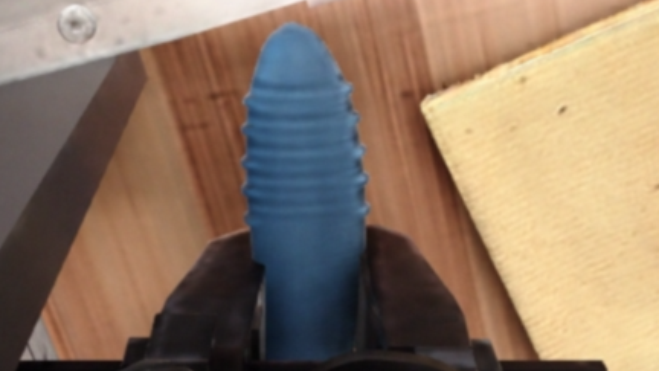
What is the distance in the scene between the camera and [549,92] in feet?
0.688

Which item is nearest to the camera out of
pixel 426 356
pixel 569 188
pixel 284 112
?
pixel 426 356

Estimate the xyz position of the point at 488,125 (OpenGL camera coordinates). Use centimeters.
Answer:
(3.6, 1.3, -21.2)

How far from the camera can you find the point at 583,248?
22.6cm

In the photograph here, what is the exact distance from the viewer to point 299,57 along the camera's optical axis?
0.544ft

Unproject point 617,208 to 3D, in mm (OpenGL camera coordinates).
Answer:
(67, -5, -223)

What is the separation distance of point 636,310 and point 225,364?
0.127 m

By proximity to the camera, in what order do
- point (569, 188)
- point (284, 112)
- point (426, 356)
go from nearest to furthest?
1. point (426, 356)
2. point (284, 112)
3. point (569, 188)

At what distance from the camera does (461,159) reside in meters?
0.213

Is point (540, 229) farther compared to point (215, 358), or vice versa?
point (540, 229)

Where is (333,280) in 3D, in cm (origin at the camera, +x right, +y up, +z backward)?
(0.1, -1.8, -17.6)

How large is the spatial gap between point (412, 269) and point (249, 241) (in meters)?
0.034

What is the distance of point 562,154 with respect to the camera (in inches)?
8.51

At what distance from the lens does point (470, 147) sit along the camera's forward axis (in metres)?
0.213

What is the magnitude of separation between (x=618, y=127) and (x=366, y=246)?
0.238 ft

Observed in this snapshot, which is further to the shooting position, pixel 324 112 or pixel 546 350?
pixel 546 350

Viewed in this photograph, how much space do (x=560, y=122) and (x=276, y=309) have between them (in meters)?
0.081

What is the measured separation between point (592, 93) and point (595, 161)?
0.016 meters

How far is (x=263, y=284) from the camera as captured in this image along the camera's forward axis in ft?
0.553

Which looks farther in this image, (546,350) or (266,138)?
(546,350)

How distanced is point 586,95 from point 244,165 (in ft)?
0.277

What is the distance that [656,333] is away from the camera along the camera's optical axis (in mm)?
236

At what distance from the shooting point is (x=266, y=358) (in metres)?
0.183
